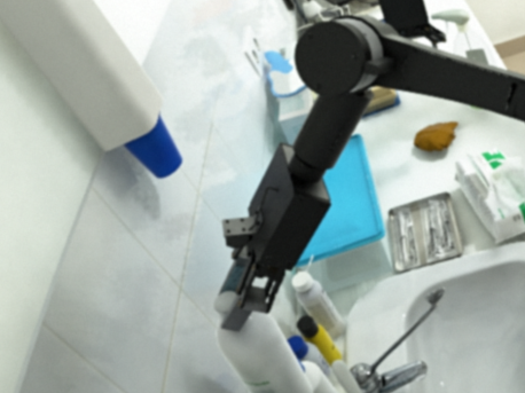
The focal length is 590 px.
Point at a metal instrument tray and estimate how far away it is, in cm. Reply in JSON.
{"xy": [417, 205], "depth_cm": 125.0}
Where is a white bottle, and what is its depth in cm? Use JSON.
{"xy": [329, 316], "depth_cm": 109.6}
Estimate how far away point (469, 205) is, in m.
1.186
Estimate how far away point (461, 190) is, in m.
1.225
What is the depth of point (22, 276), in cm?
54.9
